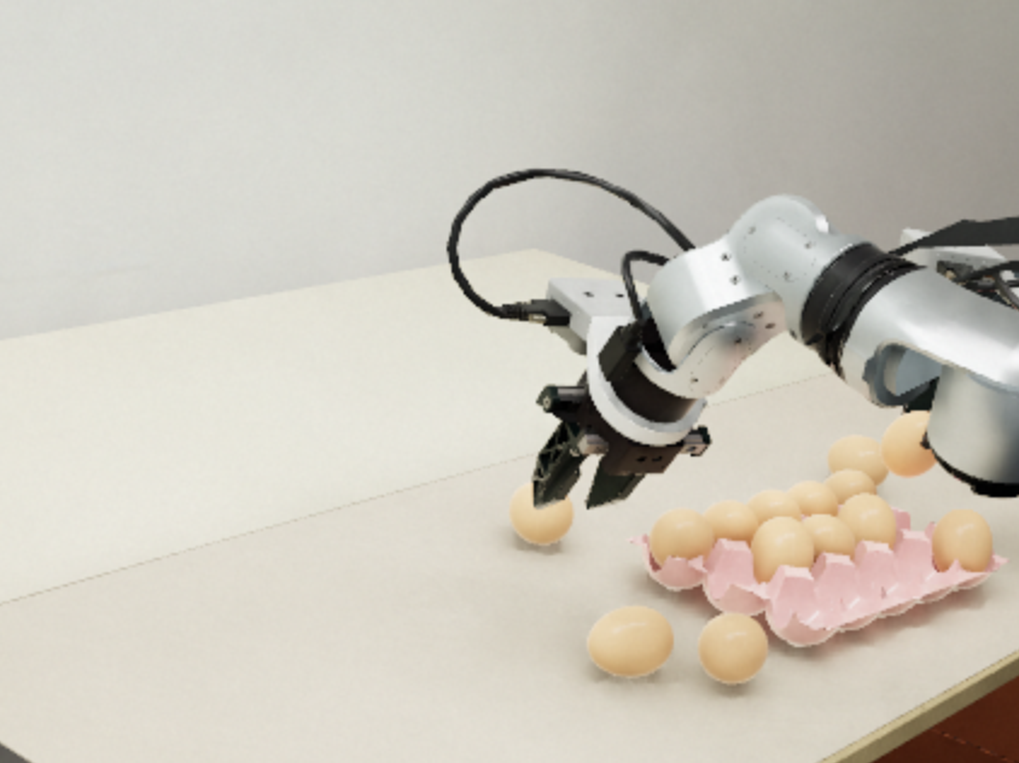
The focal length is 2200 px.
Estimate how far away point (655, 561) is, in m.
1.367
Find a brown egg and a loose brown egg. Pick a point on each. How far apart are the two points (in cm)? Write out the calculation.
Brown egg: pixel (798, 551), depth ≈ 134.2 cm
Loose brown egg: pixel (638, 628), depth ≈ 119.7 cm
Gap in the image plane ≈ 11.3 cm
Depth gap = 134.2 - 119.7 = 14.5 cm
Total distance = √(gap in the image plane² + depth gap²) = √(11.3² + 14.5²) = 18.4 cm
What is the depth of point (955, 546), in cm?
142.2
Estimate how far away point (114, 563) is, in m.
1.244
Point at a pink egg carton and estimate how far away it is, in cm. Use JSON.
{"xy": [863, 597], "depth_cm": 138.5}
